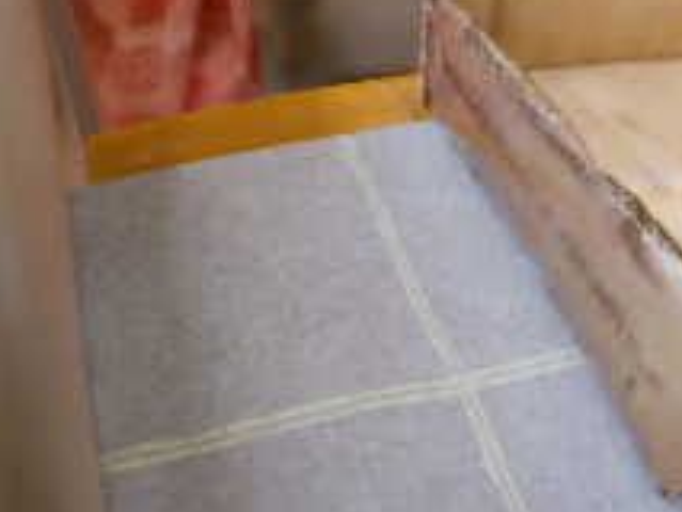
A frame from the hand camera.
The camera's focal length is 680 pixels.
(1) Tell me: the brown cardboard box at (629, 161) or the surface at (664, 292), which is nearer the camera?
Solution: Looks like the surface at (664, 292).
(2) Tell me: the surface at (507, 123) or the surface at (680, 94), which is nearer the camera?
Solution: Looks like the surface at (507, 123).
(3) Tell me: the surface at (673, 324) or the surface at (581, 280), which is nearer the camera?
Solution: Looks like the surface at (673, 324).
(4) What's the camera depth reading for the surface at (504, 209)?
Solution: Looks like 299 mm.
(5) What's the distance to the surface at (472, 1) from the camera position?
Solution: It's 327 mm away.
